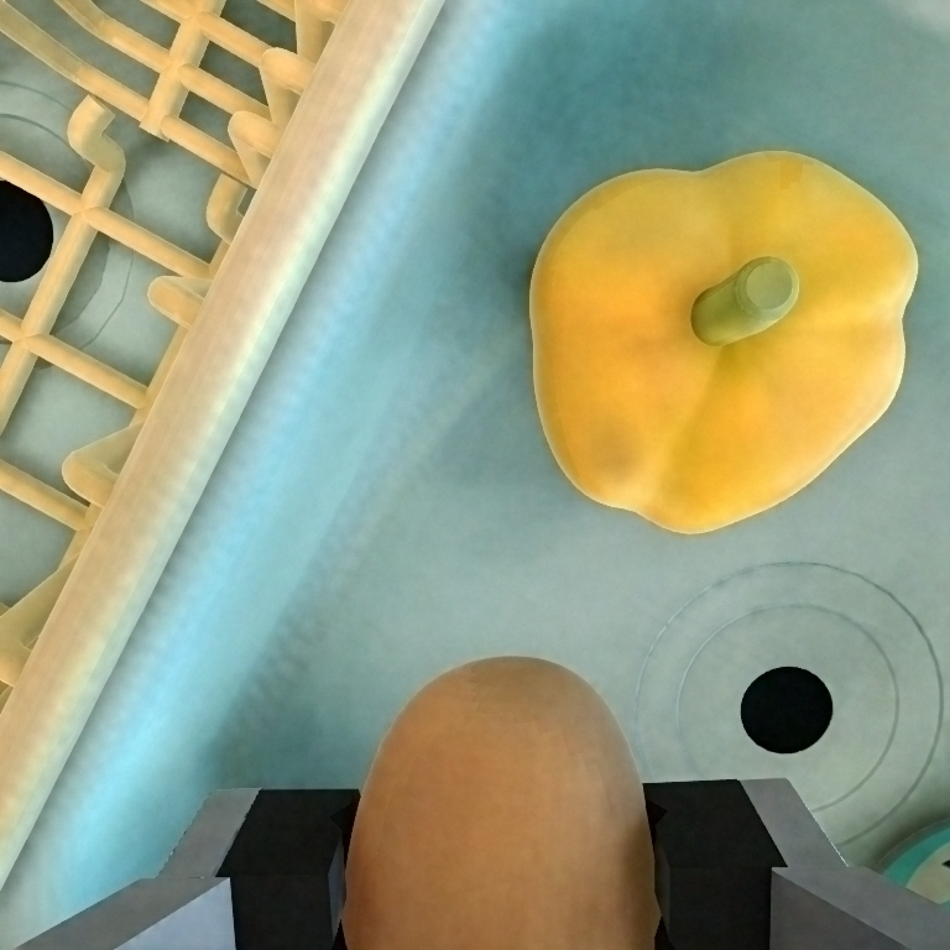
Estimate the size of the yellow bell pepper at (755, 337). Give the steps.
True span ≈ 4.6 cm
Edge pixels: (533, 372), (902, 315)
Span in the image = sqrt((902 - 533)^2 + (372 - 315)^2) = 373 px
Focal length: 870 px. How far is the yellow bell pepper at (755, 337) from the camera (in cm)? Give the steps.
Distance from the camera = focal length * true span / span in the image = 870 * 4.6 / 373 = 10.7 cm
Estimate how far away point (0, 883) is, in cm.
11.7
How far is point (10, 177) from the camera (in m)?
0.151
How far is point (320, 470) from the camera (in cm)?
13.6
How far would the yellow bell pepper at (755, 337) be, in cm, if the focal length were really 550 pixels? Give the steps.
Distance from the camera = focal length * true span / span in the image = 550 * 4.6 / 373 = 6.8 cm
